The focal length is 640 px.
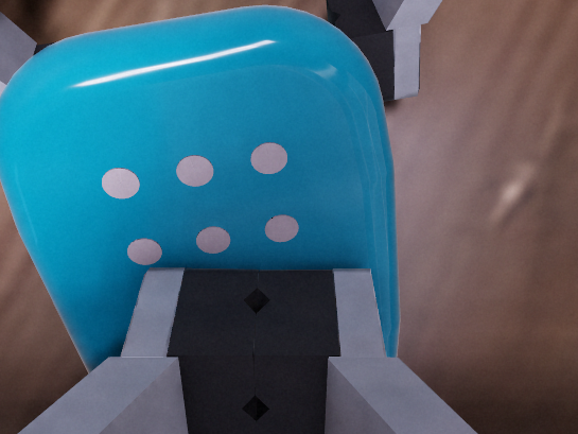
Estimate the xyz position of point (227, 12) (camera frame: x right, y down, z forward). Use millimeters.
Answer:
(-7, -23, 71)

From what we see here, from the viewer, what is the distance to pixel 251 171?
0.078 metres

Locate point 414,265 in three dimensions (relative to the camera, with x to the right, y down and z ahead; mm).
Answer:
(27, 10, 141)

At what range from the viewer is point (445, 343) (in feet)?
0.461

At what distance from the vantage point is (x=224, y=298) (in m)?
0.078

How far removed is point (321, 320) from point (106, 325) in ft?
0.111

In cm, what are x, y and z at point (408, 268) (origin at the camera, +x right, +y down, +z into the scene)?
(2.6, 1.1, 14.1)

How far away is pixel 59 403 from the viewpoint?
6.5 centimetres

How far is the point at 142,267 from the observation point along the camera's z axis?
0.281 feet

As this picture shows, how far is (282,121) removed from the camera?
74 millimetres

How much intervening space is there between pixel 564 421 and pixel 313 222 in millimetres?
91

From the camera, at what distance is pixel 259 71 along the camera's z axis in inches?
2.76

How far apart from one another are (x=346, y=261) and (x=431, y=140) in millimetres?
61

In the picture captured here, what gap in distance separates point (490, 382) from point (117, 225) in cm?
9.5

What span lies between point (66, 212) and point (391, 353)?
0.179 feet

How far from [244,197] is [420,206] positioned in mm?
69

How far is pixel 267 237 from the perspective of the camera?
0.278ft

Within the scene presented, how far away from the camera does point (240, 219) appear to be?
0.082 m
